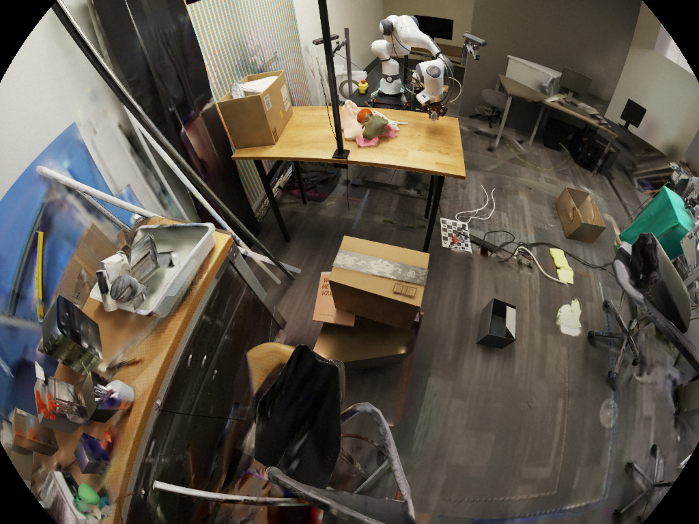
Can you measure the point at (208, 235) to the point at (534, 263) in metres?
=> approximately 2.19 metres
Can you measure the closed cardboard box seen at (371, 291) to the point at (504, 251) in metres?
=> approximately 1.53 metres
Can you measure the point at (404, 103) to the point at (562, 279) in metres?
=> approximately 1.79 metres
Can you measure the point at (250, 339) to the point at (123, 344) in metres?
=> approximately 0.60 metres
Can you see whether the point at (534, 263) or the point at (123, 344) is farther from the camera?
=> the point at (534, 263)
From the camera's point of view, is the point at (208, 235) or the closed cardboard box seen at (371, 291) farther away?
=> the closed cardboard box seen at (371, 291)
